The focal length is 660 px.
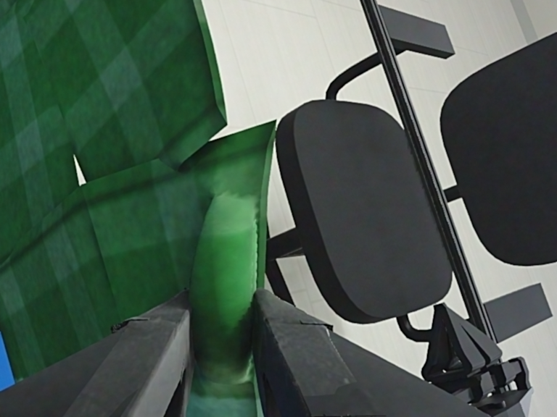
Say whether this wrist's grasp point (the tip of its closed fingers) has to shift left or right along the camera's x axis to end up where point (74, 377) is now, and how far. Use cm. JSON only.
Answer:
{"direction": "left", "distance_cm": 1.8}

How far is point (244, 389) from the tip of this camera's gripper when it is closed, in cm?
2.4

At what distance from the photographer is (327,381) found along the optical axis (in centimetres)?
9.8

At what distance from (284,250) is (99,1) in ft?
4.555

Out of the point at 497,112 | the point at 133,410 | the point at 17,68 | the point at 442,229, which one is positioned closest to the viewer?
the point at 133,410

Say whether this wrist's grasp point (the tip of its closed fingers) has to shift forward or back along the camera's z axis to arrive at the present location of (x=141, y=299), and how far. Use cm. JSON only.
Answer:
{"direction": "forward", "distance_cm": 2.2}

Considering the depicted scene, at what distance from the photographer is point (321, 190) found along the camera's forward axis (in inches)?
50.44

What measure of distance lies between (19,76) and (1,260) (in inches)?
2.57

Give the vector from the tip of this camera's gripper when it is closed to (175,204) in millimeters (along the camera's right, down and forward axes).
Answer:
(-14, -23, 11)

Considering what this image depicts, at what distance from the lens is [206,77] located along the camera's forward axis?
17.3cm

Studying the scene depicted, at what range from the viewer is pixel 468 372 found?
1.521ft

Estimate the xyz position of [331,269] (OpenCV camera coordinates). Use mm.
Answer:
(99, 114, 1228)

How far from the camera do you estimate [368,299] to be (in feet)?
4.159

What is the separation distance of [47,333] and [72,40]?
0.315 ft

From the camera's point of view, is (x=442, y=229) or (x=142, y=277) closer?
(x=142, y=277)

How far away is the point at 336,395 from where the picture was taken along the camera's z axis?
0.092 meters

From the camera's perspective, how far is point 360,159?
4.649 ft

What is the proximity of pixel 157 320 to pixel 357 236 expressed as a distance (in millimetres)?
1197

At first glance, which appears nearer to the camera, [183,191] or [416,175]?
[183,191]

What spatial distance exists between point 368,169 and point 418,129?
1.217ft

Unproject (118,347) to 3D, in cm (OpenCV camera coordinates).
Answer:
(-2.7, 2.4, 11.3)

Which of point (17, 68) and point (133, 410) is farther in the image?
point (17, 68)

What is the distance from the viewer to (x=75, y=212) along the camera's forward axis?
19.8cm

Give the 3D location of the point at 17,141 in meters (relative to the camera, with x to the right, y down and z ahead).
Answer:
(-0.090, -0.023, 0.228)

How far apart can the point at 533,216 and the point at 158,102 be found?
1.362m

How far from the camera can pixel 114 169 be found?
195mm

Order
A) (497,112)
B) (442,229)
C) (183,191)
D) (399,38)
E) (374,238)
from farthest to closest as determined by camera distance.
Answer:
1. (497,112)
2. (374,238)
3. (399,38)
4. (442,229)
5. (183,191)
